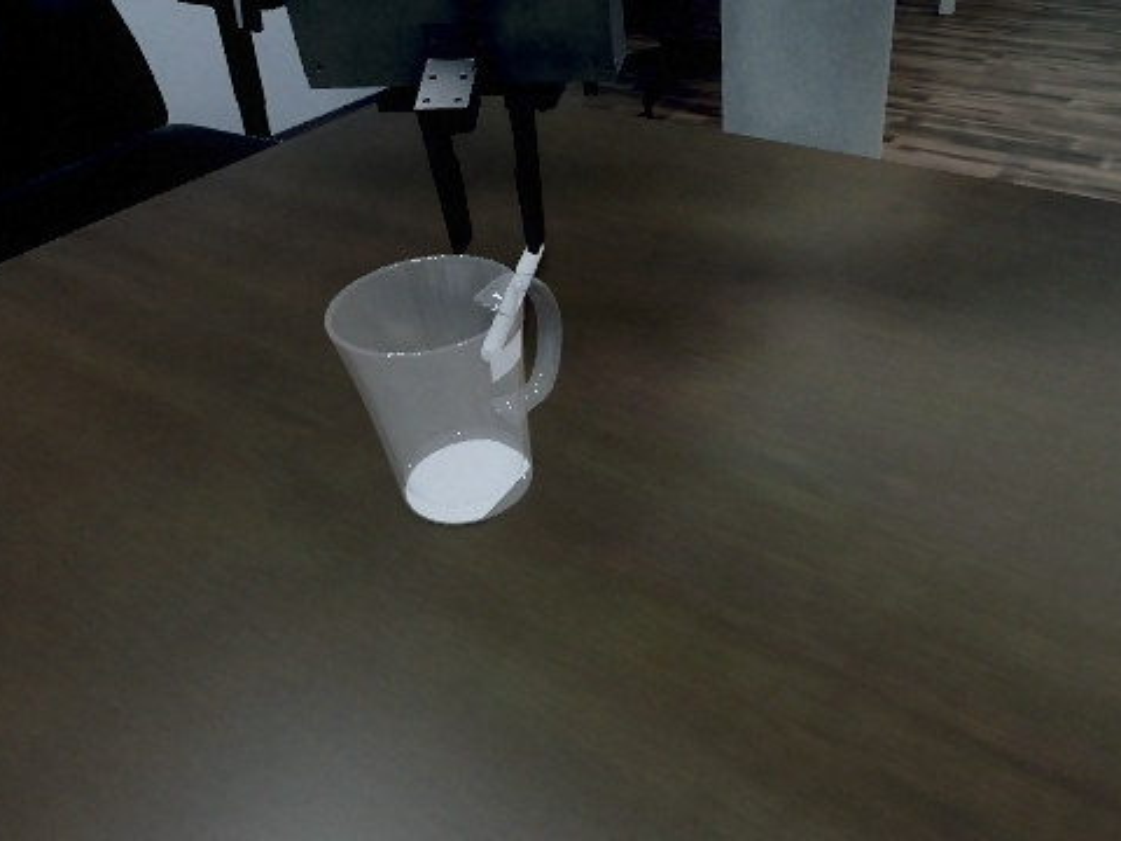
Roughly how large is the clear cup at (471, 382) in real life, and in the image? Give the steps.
Actual span ≈ 11.9 cm
Opposite edges: (415, 259), (523, 494)
Span in pixels = √((523 - 415)² + (494 - 259)²) = 259 px
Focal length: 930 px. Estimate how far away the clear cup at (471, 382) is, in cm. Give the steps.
Distance = focal length × actual span / span in pixels = 930 × 11.9 / 259 = 42.7 cm
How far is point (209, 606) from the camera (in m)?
0.405
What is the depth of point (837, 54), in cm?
81.9
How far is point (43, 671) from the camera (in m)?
0.382
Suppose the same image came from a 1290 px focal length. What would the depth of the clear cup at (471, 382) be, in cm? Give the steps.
Distance = focal length × actual span / span in pixels = 1290 × 11.9 / 259 = 59.3 cm
